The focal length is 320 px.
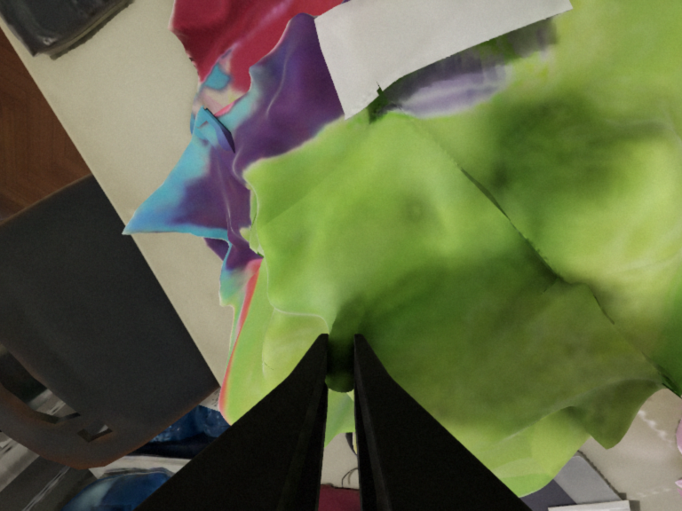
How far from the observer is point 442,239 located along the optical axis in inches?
5.77

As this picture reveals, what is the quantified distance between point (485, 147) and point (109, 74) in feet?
1.420

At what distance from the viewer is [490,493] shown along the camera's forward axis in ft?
0.143

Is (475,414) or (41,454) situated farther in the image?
(41,454)

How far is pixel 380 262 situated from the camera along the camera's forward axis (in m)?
0.143

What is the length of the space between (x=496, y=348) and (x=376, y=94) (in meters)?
0.123

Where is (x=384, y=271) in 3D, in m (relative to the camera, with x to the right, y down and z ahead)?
(0.020, 0.007, 0.137)

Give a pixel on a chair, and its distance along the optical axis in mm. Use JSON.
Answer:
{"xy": [98, 295], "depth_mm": 508}

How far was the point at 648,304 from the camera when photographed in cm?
13.0

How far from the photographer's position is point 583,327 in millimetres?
137

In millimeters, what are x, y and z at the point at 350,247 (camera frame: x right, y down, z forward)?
(5, -4, 144)

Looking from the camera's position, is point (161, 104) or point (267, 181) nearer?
point (267, 181)

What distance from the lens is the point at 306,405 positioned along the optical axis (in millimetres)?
66

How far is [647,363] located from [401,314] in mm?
108

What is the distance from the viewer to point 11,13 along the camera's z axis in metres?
0.345

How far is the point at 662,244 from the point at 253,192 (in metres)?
0.210

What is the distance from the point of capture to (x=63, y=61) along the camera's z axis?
0.379m

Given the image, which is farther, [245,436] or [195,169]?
[195,169]
